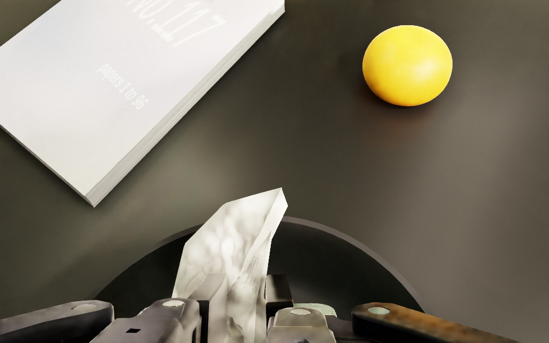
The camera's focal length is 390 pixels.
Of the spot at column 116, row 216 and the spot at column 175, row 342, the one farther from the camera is the spot at column 116, row 216.
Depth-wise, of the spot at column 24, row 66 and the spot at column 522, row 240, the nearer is the spot at column 522, row 240.
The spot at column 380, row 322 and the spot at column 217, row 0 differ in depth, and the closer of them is the spot at column 380, row 322.
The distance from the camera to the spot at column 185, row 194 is 12.2 inches.
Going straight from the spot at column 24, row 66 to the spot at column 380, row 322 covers 15.8 inches.
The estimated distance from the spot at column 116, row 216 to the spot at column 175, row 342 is 9.9 inches.
